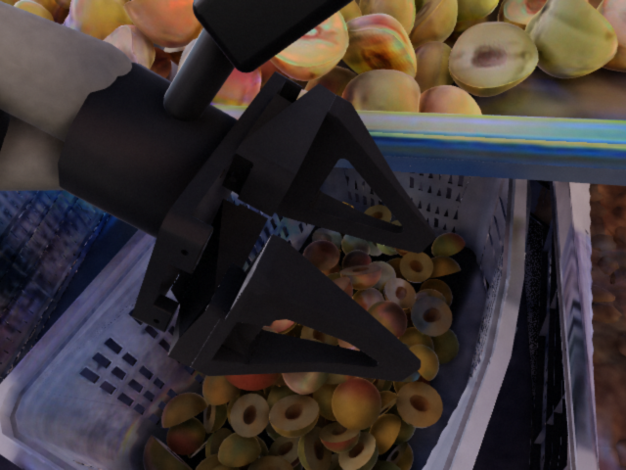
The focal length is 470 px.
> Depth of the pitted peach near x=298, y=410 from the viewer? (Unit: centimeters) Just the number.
52.6
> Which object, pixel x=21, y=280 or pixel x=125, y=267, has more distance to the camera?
pixel x=21, y=280
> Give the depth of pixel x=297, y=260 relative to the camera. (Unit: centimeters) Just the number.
14.4
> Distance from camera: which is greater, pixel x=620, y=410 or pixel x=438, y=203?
pixel x=438, y=203
